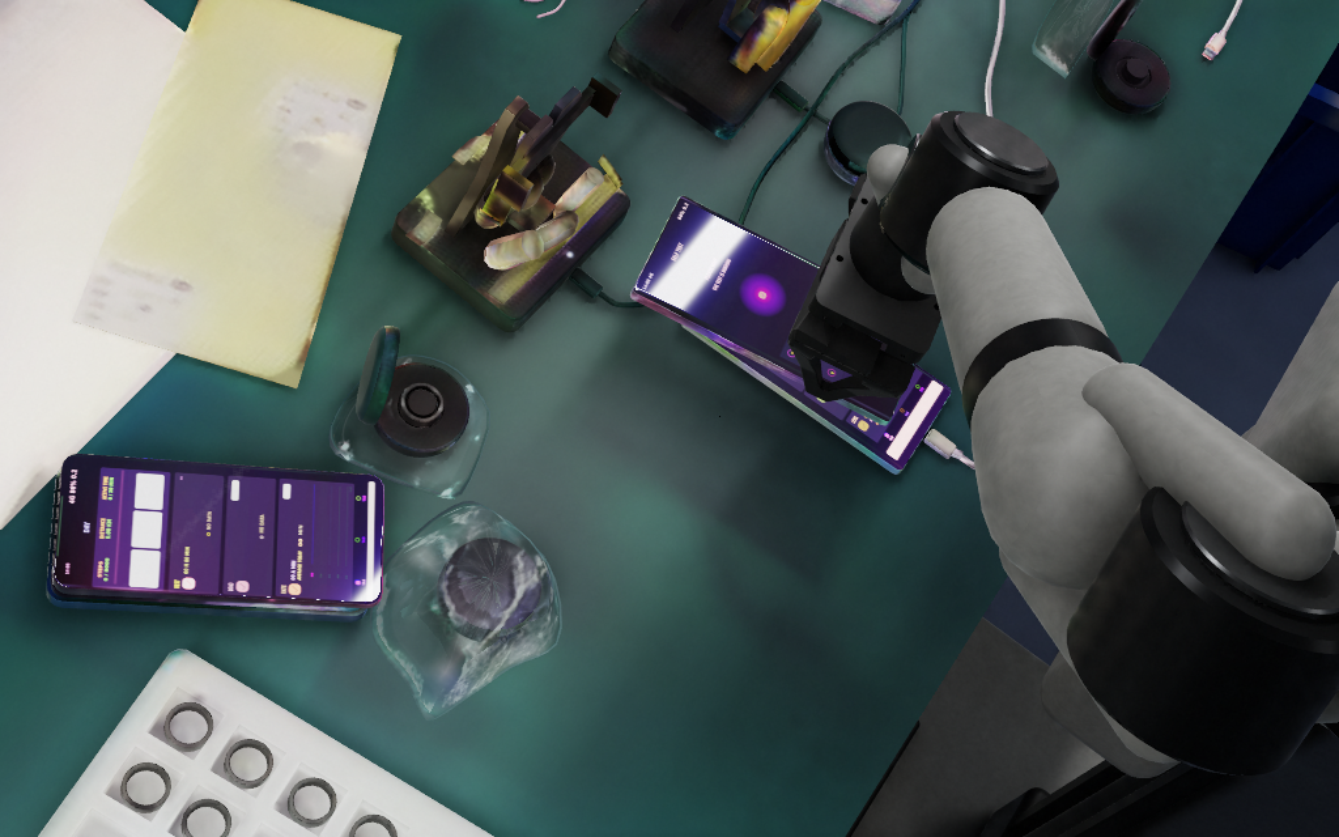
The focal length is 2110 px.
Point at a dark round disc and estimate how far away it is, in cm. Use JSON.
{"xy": [390, 387], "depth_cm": 116.8}
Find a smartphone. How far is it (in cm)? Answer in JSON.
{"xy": [739, 277], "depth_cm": 118.5}
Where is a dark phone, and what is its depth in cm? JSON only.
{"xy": [71, 602], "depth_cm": 107.5}
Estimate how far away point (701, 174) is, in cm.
130.5
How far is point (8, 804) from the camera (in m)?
1.04
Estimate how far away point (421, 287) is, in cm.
121.9
